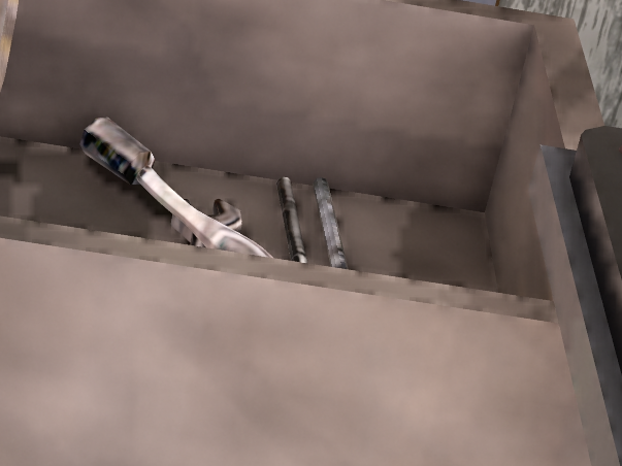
> need distance the long metal rod at pixel <322, 196> to pixel <197, 344>
Straight line: 170 millimetres.
> Is the long metal rod at pixel <322, 196> at less than 300 millimetres from the camera? Write 1 for yes and 0 for no.
0
> Tell which is farther away: pixel <197, 344> or pixel <484, 175>.
That would be pixel <484, 175>.
> Can you tell if pixel <243, 11> is closer to the camera than pixel <581, 178>? Write 1 for yes and 0 for no.
0
> From the camera's point of view, how much farther is pixel <257, 189> than pixel <128, 289>?
Looks like 178 millimetres.
> Where along the depth axis is pixel <489, 111>, counting from the camera?
That's 685 millimetres.
> Quick check: how far is pixel <484, 175> from pixel <128, 289>?
approx 214 millimetres
